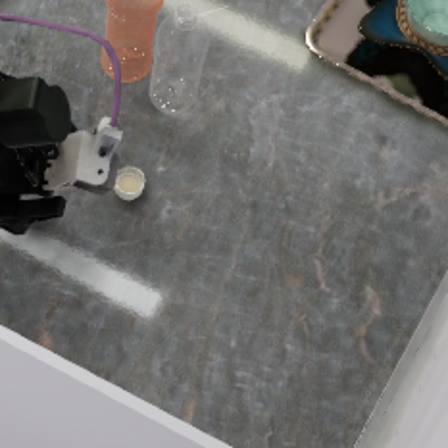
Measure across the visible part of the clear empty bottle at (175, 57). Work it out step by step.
True size ≈ 5.5 cm
Opposite edges: (154, 54), (203, 61)
Size in the image = √((203 - 154)² + (61 - 54)²) = 49 px
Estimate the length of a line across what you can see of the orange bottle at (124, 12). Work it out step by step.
True size ≈ 5.4 cm
Opposite edges: (107, 12), (157, 12)
Size in the image = 157 - 107 = 50 px
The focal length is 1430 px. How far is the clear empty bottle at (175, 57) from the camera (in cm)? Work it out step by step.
Depth = focal length × true size / size in the image = 1430 × 5.5 / 49 = 160.5 cm
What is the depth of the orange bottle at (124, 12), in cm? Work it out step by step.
Depth = focal length × true size / size in the image = 1430 × 5.4 / 50 = 154.4 cm
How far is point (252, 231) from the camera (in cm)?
159.8
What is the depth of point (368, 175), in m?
1.629
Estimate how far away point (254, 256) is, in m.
1.585
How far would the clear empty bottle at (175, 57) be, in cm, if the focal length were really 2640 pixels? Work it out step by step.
Depth = focal length × true size / size in the image = 2640 × 5.5 / 49 = 296.3 cm
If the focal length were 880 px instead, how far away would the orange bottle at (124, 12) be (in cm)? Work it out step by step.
Depth = focal length × true size / size in the image = 880 × 5.4 / 50 = 95.0 cm
